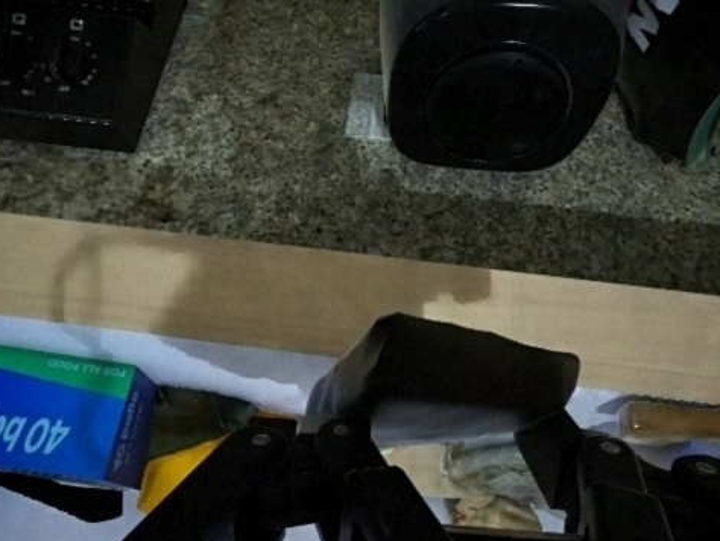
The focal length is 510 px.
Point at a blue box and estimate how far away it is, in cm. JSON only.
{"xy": [81, 411], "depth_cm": 34.9}
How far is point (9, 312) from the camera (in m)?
0.297
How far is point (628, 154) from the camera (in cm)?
68.6
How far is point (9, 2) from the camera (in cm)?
68.7
